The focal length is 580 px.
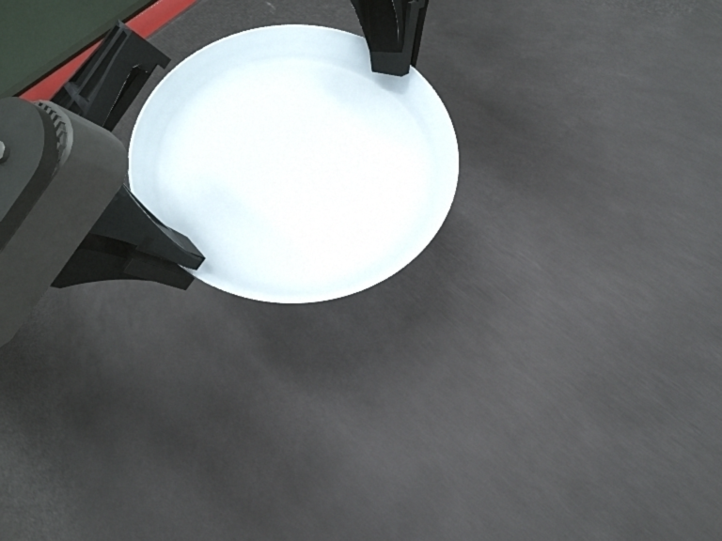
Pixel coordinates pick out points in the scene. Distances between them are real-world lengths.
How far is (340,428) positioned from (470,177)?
237mm

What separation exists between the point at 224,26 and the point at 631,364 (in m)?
0.467

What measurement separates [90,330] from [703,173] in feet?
1.715

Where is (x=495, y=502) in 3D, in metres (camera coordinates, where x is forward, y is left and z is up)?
(0.391, -0.091, -0.157)

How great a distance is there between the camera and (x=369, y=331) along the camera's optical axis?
43.6cm

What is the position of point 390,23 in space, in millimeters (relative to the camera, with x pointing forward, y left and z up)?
(347, -18, 149)

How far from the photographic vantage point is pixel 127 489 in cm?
38.5

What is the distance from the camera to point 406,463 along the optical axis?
39.9 centimetres

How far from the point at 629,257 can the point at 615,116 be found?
0.468 ft

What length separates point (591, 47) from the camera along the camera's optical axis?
55.9 centimetres

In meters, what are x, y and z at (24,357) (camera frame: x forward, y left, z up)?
(0.418, 0.244, -0.063)

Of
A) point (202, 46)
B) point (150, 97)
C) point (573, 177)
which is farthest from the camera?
point (202, 46)

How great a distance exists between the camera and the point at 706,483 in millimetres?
401

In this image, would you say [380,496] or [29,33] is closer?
[380,496]

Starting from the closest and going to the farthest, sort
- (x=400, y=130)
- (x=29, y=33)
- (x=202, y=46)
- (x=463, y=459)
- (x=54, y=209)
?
1. (x=54, y=209)
2. (x=400, y=130)
3. (x=463, y=459)
4. (x=202, y=46)
5. (x=29, y=33)

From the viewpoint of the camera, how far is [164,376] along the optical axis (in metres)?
0.417

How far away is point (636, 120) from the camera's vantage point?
52.5 centimetres

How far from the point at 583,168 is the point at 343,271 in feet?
0.921

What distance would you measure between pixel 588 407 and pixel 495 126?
0.253 m

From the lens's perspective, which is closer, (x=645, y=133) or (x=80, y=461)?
(x=80, y=461)

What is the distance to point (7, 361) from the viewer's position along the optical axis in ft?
1.367

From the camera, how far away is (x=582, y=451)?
40.6 cm
